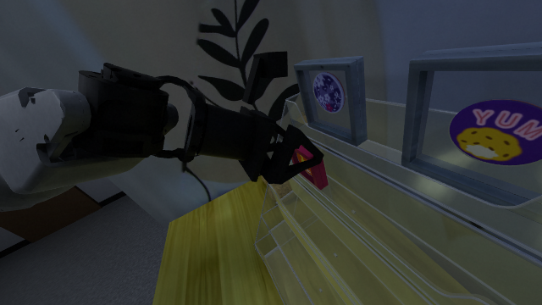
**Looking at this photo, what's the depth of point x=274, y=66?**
0.184 m

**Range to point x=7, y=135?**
0.156 m

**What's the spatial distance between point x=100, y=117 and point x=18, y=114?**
0.070 m

